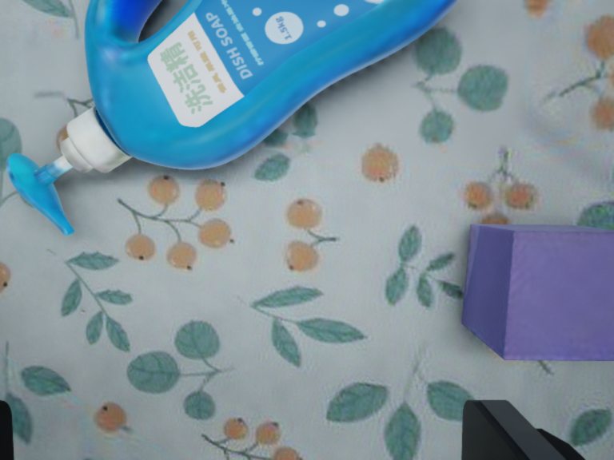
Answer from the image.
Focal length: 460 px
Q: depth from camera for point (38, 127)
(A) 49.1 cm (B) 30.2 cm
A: B
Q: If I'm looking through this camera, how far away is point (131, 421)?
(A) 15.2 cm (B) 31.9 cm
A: B
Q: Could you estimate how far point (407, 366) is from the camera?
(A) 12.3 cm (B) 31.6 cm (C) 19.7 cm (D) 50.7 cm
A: B
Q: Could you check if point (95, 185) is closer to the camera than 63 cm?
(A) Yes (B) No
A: A
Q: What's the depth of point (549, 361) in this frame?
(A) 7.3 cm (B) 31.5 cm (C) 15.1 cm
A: B
